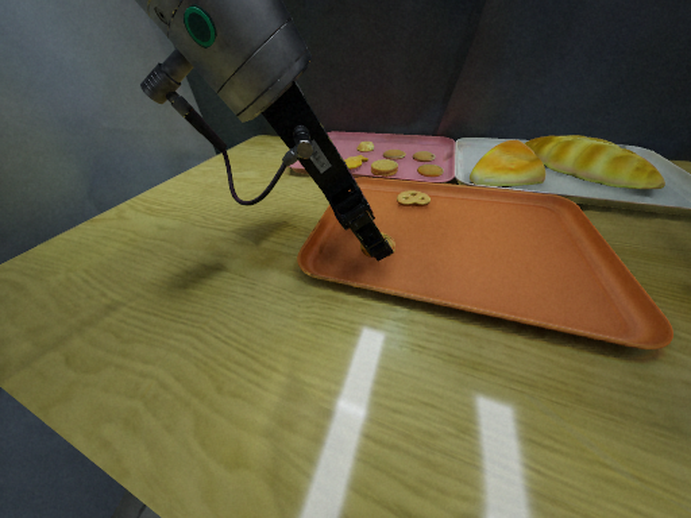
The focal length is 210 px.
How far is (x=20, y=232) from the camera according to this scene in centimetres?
31.2

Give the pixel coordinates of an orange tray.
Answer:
(464, 265)

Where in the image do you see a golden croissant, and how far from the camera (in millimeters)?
(587,163), 312 millimeters

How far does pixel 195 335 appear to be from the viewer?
18.5cm

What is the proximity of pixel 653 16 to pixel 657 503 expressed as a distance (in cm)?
54.9

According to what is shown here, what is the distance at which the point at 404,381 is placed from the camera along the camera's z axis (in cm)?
15.2

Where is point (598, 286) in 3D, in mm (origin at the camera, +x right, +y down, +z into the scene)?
(232, 25, 193)

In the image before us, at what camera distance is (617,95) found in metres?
0.341

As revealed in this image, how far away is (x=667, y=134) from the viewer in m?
0.350

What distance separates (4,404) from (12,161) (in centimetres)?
38.9

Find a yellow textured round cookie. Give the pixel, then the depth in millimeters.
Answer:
(377, 167), 366 millimeters

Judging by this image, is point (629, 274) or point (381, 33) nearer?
point (629, 274)

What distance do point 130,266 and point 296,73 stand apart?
11.49 inches

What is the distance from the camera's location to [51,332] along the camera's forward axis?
0.641ft

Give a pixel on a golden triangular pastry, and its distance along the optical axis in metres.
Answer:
[505, 162], 0.312 metres

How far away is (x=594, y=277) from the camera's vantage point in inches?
7.89

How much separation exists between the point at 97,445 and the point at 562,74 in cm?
69.9

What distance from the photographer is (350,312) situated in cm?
19.3

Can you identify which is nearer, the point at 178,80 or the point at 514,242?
the point at 178,80

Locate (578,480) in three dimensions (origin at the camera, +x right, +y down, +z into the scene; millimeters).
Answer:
(126, 120, 114)

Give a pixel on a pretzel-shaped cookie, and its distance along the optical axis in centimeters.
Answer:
(421, 197), 30.1 centimeters
